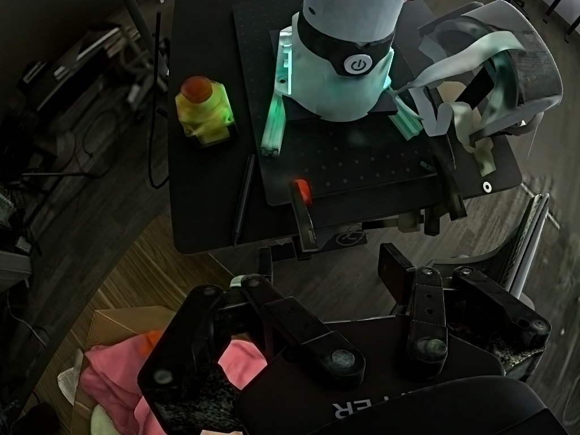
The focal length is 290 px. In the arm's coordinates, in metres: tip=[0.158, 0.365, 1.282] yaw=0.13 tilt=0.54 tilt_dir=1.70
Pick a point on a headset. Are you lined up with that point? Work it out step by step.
Headset: at (466, 25)
Going straight down, the gripper lands at: (292, 286)
Offset right in the image ≈ 0.226 m
Offset up in the image ≈ 0.280 m
Image right, in the arm's axes = (cos(yaw), sin(yaw)) = (cos(0.13), sin(0.13)) = (0.992, 0.130)
Image up, in the arm's axes = (-sin(yaw), cos(yaw)) = (-0.130, 0.992)
Move = offset right · image right + offset up · image up = 0.226 · (0.992, 0.130) + 0.280 · (-0.130, 0.992) = (0.188, 0.307) m
New position = tip + move = (0.158, 0.365) + (0.188, 0.307) = (0.346, 0.672) m
Distance to move = √(0.188² + 0.307²) = 0.360 m
Lined up (within 0.02 m)? 0.360 ≥ 0.02, so no
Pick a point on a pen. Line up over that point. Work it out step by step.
Pen: at (251, 168)
Going straight down, the gripper lands at: (292, 286)
Offset right in the image ≈ -0.066 m
Offset up in the image ≈ 0.155 m
Image right, in the arm's axes = (cos(yaw), sin(yaw)) = (cos(0.13), sin(0.13)) = (0.992, 0.130)
Image up, in the arm's axes = (-sin(yaw), cos(yaw)) = (-0.130, 0.992)
Move = offset right · image right + offset up · image up = -0.066 · (0.992, 0.130) + 0.155 · (-0.130, 0.992) = (-0.086, 0.145) m
New position = tip + move = (0.158, 0.365) + (-0.086, 0.145) = (0.072, 0.510) m
Distance to move = √((-0.086)² + 0.145²) = 0.169 m
Already lined up (within 0.02 m)? 0.169 ≥ 0.02, so no
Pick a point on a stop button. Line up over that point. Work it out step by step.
Stop button: at (210, 98)
Going straight down, the gripper lands at: (292, 286)
Offset right in the image ≈ -0.117 m
Offset up in the image ≈ 0.240 m
Image right, in the arm's axes = (cos(yaw), sin(yaw)) = (cos(0.13), sin(0.13)) = (0.992, 0.130)
Image up, in the arm's axes = (-sin(yaw), cos(yaw)) = (-0.130, 0.992)
Move = offset right · image right + offset up · image up = -0.117 · (0.992, 0.130) + 0.240 · (-0.130, 0.992) = (-0.147, 0.223) m
New position = tip + move = (0.158, 0.365) + (-0.147, 0.223) = (0.011, 0.588) m
Distance to move = √((-0.147)² + 0.223²) = 0.267 m
Already lined up (within 0.02 m)? 0.267 ≥ 0.02, so no
